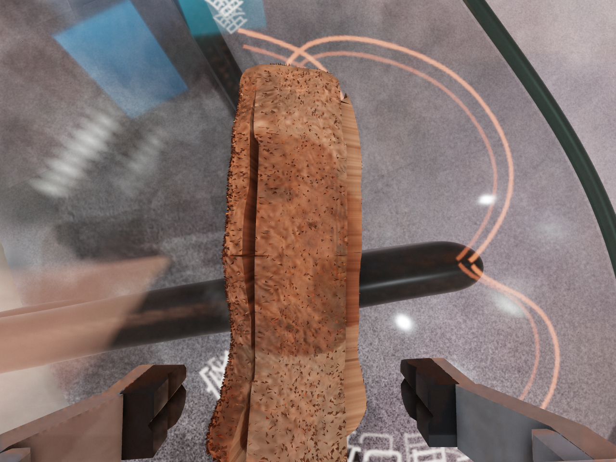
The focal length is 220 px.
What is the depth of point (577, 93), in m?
0.559
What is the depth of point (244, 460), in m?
0.086
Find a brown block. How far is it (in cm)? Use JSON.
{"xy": [314, 172], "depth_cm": 9.1}
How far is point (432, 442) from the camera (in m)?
0.063
